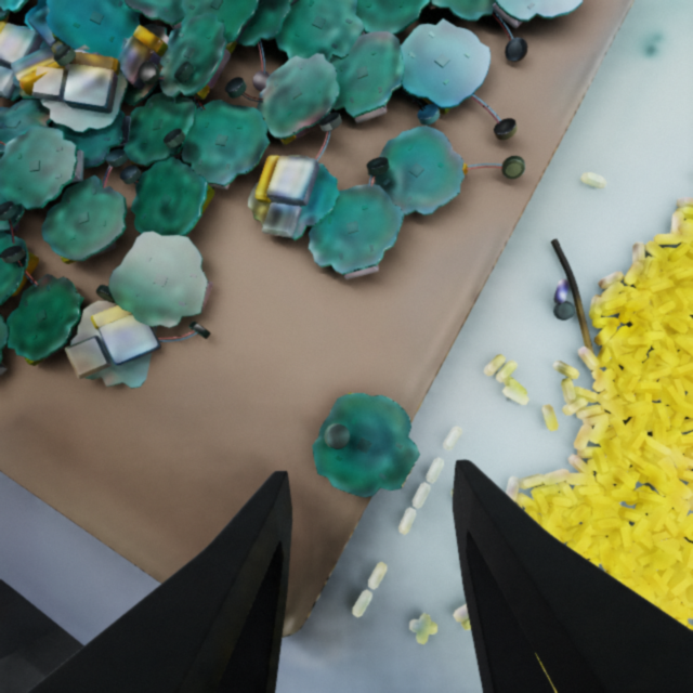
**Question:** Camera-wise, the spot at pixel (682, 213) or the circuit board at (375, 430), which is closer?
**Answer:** The circuit board at (375, 430).

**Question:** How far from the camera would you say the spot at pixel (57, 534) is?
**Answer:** 16.5 cm.

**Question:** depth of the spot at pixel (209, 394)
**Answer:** 13.9 cm.

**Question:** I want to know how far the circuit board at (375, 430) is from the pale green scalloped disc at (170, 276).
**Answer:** 6.9 cm.

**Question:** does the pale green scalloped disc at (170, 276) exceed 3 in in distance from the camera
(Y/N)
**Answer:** Y.

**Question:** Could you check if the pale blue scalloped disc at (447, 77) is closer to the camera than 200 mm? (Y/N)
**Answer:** Y.

